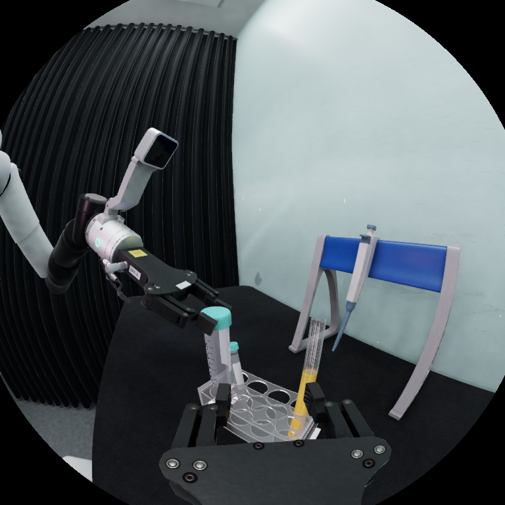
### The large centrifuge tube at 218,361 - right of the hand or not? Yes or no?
No

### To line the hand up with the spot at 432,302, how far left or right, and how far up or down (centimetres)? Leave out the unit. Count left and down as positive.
[-35.4, -0.1]

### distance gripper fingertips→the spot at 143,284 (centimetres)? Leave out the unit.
16.6

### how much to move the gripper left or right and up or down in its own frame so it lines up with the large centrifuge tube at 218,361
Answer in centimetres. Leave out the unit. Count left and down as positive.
[4.8, 2.4]

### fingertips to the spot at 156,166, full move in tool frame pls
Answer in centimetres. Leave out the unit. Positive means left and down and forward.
[12.9, -20.1, 8.0]

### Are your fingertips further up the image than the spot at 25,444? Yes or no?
Yes

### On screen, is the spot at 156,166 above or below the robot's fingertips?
Above

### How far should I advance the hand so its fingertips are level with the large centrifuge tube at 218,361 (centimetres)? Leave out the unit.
8.4

